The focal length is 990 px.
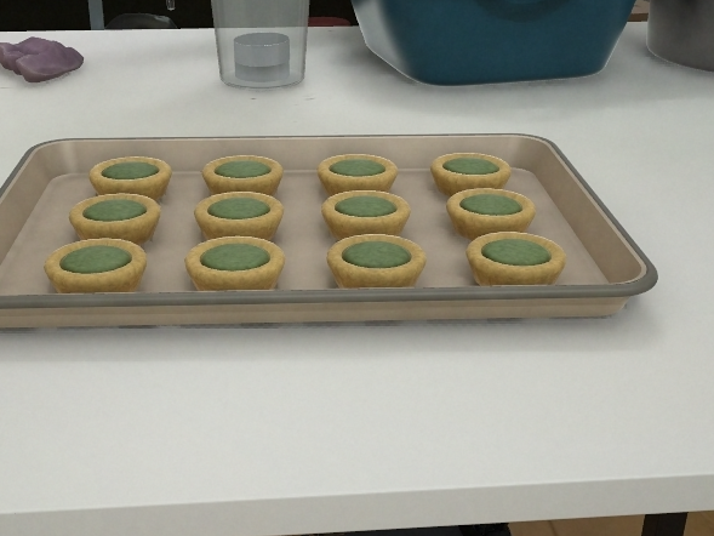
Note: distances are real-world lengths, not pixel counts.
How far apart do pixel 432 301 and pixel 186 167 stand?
9.75 inches

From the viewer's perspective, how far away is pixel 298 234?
1.809ft

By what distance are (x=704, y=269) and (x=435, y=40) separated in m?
0.36

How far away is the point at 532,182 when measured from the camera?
24.87 inches

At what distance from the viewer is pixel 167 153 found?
63.6 centimetres

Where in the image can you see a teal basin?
(584, 11)

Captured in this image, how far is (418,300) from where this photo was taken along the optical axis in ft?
1.46

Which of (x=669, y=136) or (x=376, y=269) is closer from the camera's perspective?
(x=376, y=269)

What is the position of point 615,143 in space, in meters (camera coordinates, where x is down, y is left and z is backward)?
(-0.089, -0.184, -0.714)

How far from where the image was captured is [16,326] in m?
0.45

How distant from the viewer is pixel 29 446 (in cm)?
37.1

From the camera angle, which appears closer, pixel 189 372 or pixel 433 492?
pixel 433 492

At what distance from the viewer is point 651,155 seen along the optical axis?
2.267 ft

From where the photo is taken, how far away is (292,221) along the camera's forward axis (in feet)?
1.87

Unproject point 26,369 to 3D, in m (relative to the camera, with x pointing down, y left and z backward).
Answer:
(0.044, 0.142, -0.421)

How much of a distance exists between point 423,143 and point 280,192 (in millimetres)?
104

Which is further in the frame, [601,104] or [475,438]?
[601,104]

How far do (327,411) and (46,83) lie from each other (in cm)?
56.2
